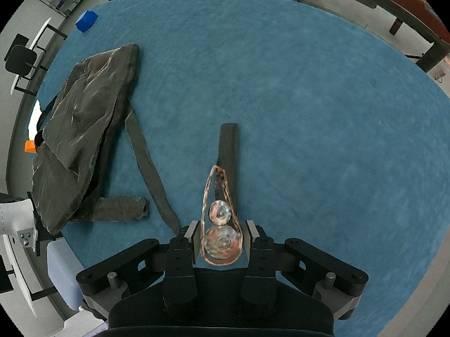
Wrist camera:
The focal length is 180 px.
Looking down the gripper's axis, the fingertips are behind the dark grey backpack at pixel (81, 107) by 0.13 meters.
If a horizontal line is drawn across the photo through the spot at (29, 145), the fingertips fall below it.
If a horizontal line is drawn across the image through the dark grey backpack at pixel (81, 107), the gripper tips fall below it.
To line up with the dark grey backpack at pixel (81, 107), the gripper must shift left.
